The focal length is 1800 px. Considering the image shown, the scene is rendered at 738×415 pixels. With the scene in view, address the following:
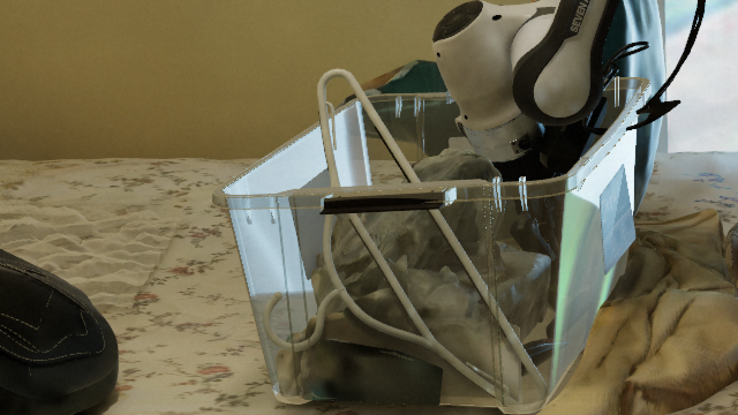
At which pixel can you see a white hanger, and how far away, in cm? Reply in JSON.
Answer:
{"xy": [381, 128], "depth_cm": 193.2}

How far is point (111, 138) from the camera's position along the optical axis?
11.054 feet

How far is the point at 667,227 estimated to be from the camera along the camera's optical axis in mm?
2407

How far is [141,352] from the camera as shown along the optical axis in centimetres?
215.4

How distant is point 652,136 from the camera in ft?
8.149

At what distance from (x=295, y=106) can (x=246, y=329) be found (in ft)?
3.640

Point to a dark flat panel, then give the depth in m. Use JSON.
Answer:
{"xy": [333, 375], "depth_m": 1.894}

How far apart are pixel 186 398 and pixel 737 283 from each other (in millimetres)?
753

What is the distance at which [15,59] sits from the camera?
3.370 metres

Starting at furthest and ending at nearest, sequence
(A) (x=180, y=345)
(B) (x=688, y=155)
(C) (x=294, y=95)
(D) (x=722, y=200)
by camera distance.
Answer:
(C) (x=294, y=95)
(B) (x=688, y=155)
(D) (x=722, y=200)
(A) (x=180, y=345)

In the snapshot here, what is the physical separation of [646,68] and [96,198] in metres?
0.950

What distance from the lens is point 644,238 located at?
2.284 metres

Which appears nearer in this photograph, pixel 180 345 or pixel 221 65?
pixel 180 345

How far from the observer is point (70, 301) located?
6.753ft

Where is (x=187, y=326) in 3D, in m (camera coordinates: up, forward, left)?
(-0.149, 2.240, 0.226)

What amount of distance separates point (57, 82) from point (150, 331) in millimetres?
1236

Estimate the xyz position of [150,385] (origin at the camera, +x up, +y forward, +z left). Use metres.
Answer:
(-0.201, 2.029, 0.247)

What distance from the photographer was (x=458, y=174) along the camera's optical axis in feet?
6.341
